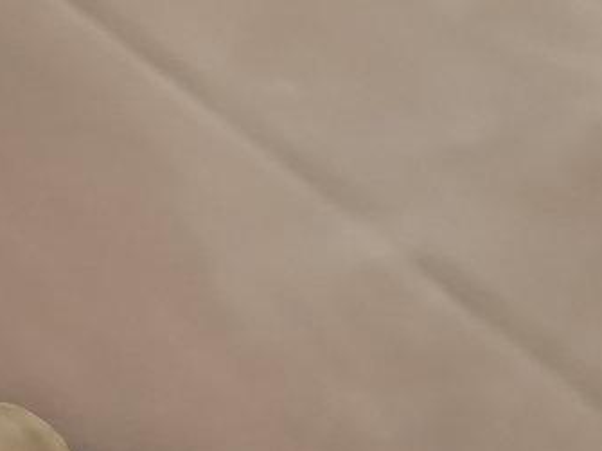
nearer item, the spot at column 550, row 76 vs the spot at column 178, row 419: the spot at column 178, row 419
Euclidean distance the spot at column 421, row 372 to the spot at column 383, row 351: 7mm
estimated 3D distance, the spot at column 550, row 76 to the spot at column 85, row 261: 92mm
